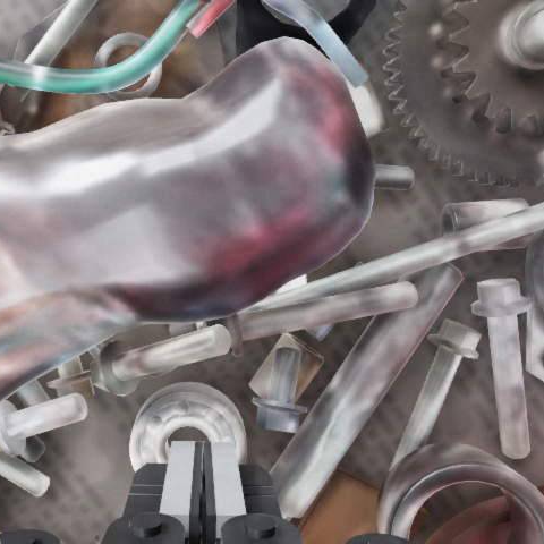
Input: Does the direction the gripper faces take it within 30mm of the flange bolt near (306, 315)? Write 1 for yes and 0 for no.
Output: 0
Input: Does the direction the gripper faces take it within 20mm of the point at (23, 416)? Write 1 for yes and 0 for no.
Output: 0
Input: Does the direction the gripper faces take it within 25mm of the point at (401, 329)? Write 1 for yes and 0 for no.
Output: 0
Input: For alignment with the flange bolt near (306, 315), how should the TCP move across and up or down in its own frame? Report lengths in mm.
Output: 23 to the right, then 37 up
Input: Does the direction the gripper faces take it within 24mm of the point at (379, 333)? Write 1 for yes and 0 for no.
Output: 0
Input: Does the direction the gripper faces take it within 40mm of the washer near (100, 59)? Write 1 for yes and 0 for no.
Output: 0
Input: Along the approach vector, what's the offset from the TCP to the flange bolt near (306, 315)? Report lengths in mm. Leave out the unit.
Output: 10
